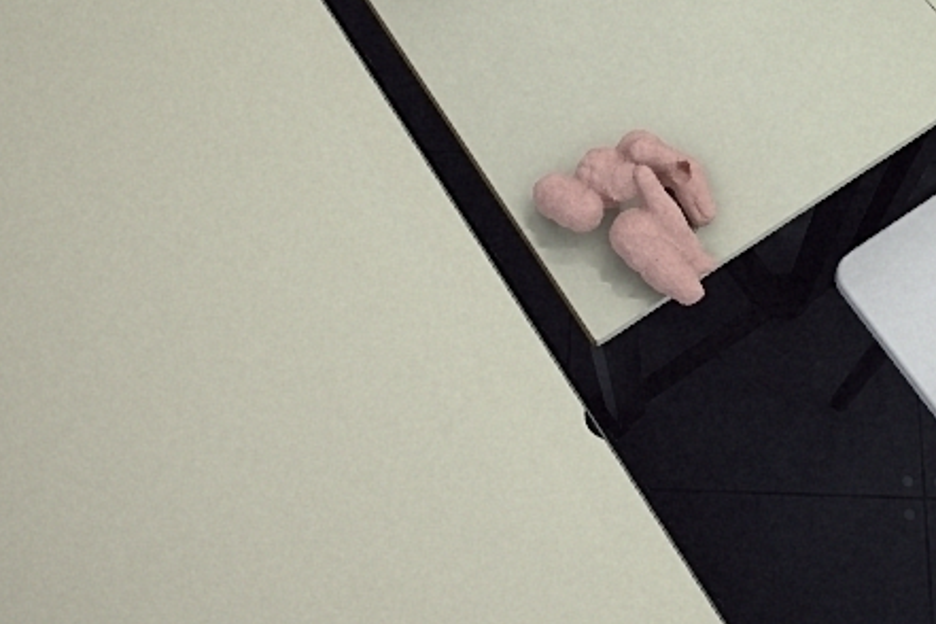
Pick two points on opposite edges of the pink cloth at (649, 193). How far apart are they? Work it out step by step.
Real size ≈ 9.0 cm
Edges: (613, 248), (678, 150)
Size in the image = sqrt((678 - 613)^2 + (248 - 150)^2) = 118 px
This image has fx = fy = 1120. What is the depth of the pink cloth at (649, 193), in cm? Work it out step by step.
Distance from the camera = focal length * real size / size in the image = 1120 * 9.0 / 118 = 85.4 cm
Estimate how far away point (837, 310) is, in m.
1.66
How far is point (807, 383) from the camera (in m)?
1.62
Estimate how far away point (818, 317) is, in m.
1.65
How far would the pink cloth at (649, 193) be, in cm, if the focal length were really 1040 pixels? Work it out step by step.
Distance from the camera = focal length * real size / size in the image = 1040 * 9.0 / 118 = 79.3 cm
